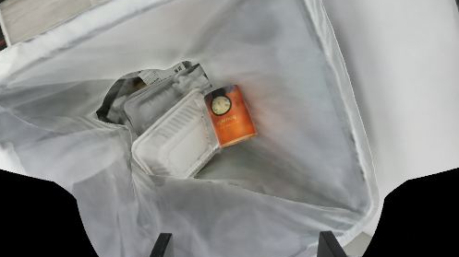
Shift the hand to face the orange cylindrical container at 224,112: how much over and up or down (centimetres)? Count right and up as positive. [-2, +4]
In this wrist-cam shot, should you move up or down to point straight at the spot at 349,122? up
If the end effector travels 53 cm straight along where it's pointed, does it stop short of the orange cylindrical container at 224,112? (Y/N) N
gripper has to go right for the spot at 349,122? (Y/N) Y
Along the approach direction, how far is the spot at 349,122 past the fingertips (centimetres)? 16
